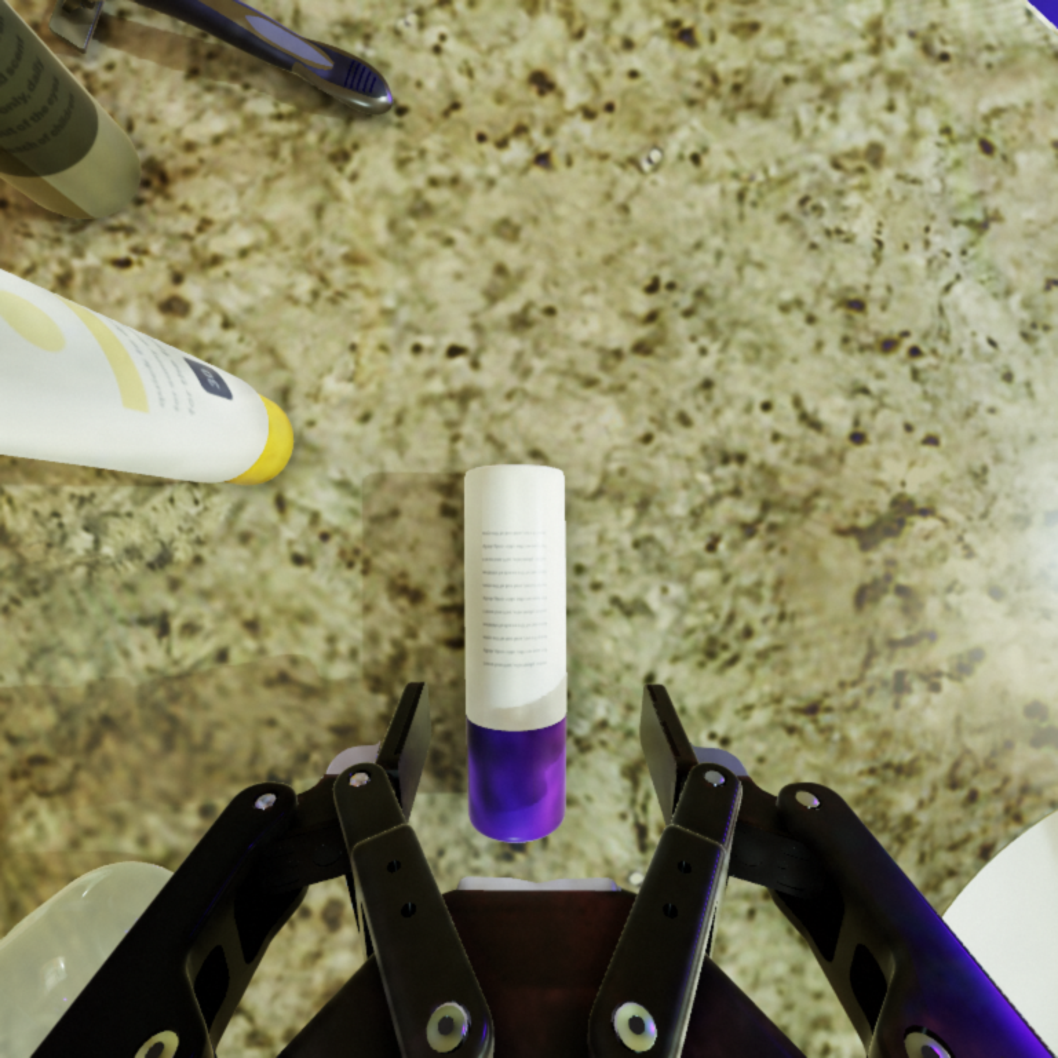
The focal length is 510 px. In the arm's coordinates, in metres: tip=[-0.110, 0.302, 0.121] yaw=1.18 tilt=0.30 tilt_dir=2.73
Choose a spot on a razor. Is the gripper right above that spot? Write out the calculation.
Razor: pixel (335, 81)
Spot straight below the gripper: (533, 675)
Error right in the picture ≈ -0.073 m
Error up in the picture ≈ 0.220 m
Picture right, in the arm's axes = (cos(yaw), sin(yaw)) = (cos(1.18), sin(1.18)) = (0.381, 0.925)
Picture up, in the arm's axes = (-sin(yaw), cos(yaw)) = (-0.925, 0.381)
Move = error right × picture right + error up × picture up = -0.073 × (0.381, 0.925) + 0.220 × (-0.925, 0.381) = (-0.231, 0.016) m
New position = tip + move = (-0.110, 0.302) + (-0.231, 0.016) = (-0.341, 0.318) m
Distance to move = √((-0.231)² + 0.016²) = 0.232 m
Lined up (within 0.02 m)? 0.232 ≥ 0.02, so no
